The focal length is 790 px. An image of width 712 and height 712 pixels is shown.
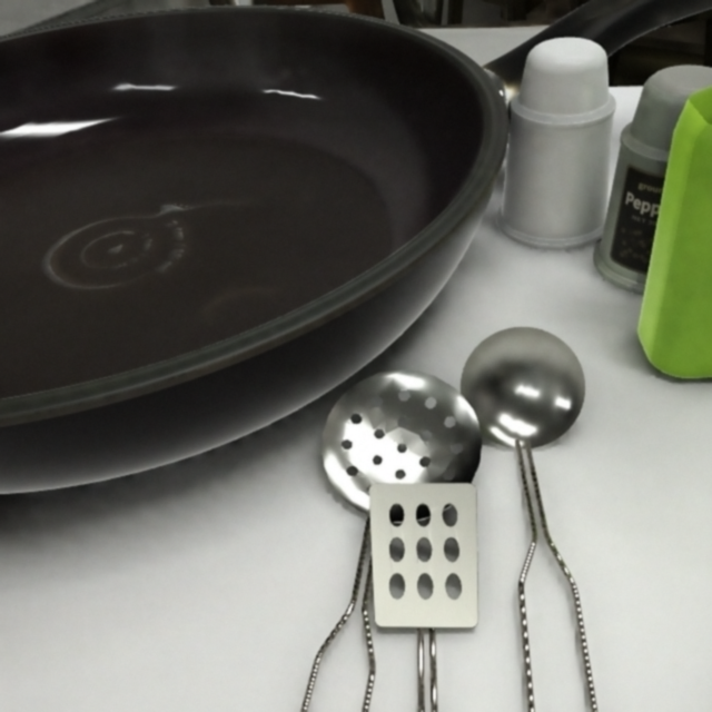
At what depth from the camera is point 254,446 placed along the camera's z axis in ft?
0.80

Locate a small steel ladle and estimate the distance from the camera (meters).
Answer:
[511,398], 0.239 meters

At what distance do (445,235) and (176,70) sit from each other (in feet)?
0.87

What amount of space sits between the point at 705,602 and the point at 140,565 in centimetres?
14.5

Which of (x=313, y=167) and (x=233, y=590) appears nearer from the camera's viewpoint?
(x=233, y=590)

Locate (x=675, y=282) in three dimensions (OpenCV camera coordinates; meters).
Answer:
(0.093, -0.022, 0.228)

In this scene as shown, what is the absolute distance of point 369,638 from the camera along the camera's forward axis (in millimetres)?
187

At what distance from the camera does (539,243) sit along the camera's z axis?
31.1 centimetres

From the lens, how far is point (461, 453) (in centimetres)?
22.4

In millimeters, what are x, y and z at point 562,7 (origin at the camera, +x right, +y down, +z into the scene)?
(361, -611, 1375)

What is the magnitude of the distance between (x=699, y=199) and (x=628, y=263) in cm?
7.3

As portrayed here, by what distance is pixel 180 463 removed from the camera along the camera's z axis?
24.1 cm

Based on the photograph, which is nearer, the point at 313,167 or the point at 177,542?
the point at 177,542

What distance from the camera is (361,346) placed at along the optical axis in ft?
0.73

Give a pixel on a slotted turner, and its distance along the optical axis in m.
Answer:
(386, 613), 0.191 m

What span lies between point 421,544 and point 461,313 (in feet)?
0.34

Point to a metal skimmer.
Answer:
(369, 475)

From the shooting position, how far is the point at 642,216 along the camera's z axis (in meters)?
0.27

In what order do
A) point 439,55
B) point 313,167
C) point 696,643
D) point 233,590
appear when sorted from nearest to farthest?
point 696,643 < point 233,590 < point 439,55 < point 313,167

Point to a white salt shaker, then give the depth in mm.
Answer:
(552, 176), 294 mm

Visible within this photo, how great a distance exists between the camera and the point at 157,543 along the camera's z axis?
0.22 m
